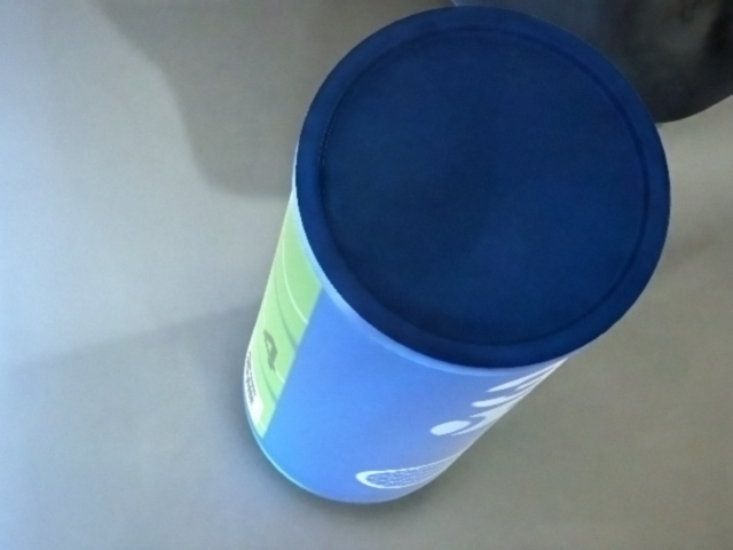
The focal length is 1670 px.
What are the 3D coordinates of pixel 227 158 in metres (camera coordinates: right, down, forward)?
(-0.046, -0.038, 0.550)

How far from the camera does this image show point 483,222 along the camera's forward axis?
0.338m

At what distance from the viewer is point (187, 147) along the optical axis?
54.9 cm

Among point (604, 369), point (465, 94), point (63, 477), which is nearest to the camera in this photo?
point (465, 94)

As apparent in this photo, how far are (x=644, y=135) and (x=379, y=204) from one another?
58 millimetres

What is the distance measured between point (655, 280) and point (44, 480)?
0.692 ft

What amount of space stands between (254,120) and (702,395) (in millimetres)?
174

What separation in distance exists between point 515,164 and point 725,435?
0.772 ft

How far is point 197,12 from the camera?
1.848ft

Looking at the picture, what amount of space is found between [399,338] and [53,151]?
246 millimetres

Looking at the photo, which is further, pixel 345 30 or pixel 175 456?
pixel 345 30

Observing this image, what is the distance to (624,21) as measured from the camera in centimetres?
48.0

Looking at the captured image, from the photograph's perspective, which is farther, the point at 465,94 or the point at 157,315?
the point at 157,315

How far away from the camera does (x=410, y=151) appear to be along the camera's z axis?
0.340 metres

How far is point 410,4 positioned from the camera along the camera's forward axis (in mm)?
575

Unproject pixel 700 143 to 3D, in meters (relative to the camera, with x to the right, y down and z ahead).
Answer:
(0.115, -0.045, 0.576)

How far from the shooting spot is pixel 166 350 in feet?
1.737

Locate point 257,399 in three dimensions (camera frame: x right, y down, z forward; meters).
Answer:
(-0.032, 0.036, 0.488)

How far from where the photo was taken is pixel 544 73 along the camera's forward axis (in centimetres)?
34.9

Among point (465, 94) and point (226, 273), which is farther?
point (226, 273)

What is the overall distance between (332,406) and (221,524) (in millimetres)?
123

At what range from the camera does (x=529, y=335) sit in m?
0.333

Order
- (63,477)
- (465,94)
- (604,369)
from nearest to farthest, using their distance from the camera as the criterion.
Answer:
(465,94), (63,477), (604,369)
